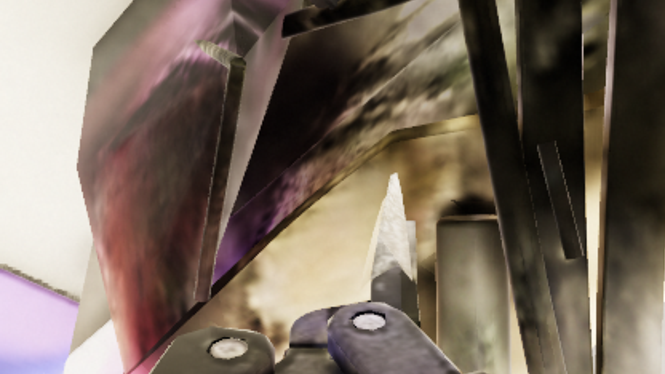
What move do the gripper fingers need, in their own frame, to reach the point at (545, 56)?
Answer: 0.003 meters left; 0.036 meters up; 0.007 meters forward
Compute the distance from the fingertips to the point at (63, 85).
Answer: 0.210 meters
